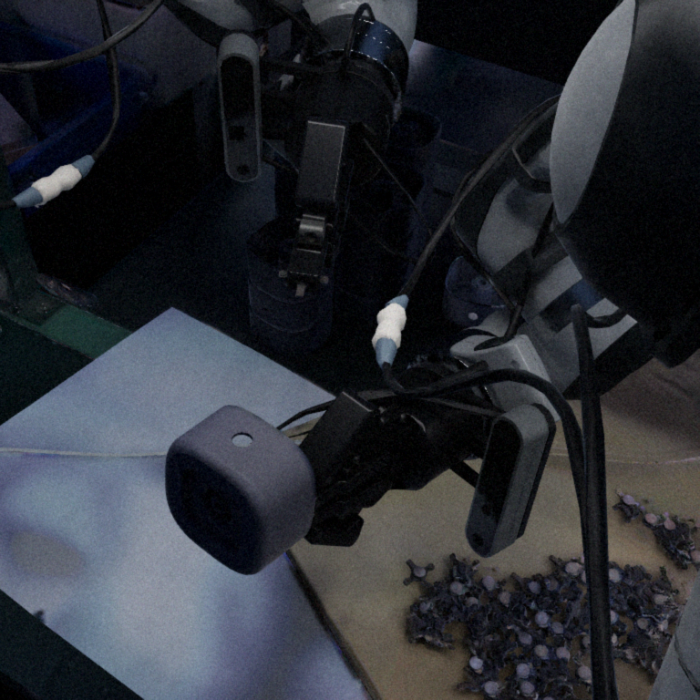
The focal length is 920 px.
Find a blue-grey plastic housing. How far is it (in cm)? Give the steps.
Position in the image: (253, 509)
Opposite edges: (192, 428), (288, 548)
Apparent span = sqrt((288 - 192)^2 + (548 - 428)^2) = 154 px
True span: about 8.8 cm
Depth = focal length * true span / apparent span = 920 * 8.8 / 154 = 52.6 cm
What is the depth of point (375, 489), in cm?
61.2
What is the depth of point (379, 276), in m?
0.98
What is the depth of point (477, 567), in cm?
82.0
